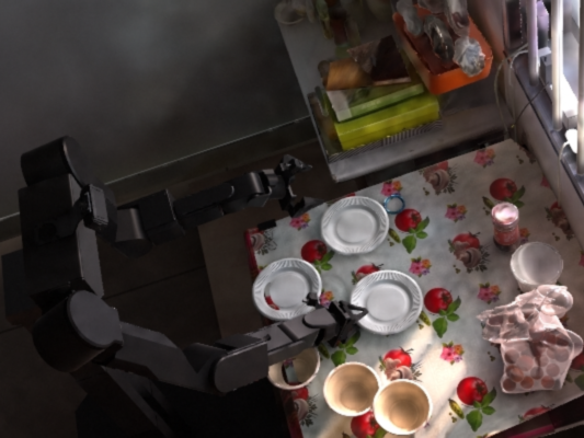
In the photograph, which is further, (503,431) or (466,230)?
(466,230)

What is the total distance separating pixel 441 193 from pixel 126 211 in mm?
827

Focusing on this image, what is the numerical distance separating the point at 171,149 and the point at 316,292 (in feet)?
4.140

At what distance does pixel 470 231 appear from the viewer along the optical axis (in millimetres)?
2549

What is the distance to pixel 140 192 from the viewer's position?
3.749 meters

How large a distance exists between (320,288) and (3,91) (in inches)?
52.56

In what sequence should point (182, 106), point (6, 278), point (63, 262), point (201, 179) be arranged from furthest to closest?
point (201, 179)
point (182, 106)
point (6, 278)
point (63, 262)

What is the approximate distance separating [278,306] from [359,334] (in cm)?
23.0

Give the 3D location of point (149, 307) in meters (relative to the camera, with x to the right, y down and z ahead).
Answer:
(-0.498, 0.308, 3.486)

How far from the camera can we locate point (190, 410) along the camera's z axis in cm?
294.9

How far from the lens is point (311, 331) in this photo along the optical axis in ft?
7.602

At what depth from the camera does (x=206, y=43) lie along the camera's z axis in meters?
3.241

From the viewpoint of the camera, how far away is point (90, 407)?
3027 millimetres

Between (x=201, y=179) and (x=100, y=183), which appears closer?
(x=100, y=183)

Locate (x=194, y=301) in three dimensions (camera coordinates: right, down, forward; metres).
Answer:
(-0.338, 0.287, 3.457)

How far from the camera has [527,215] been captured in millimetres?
2539

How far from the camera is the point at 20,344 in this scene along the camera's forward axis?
3522 millimetres
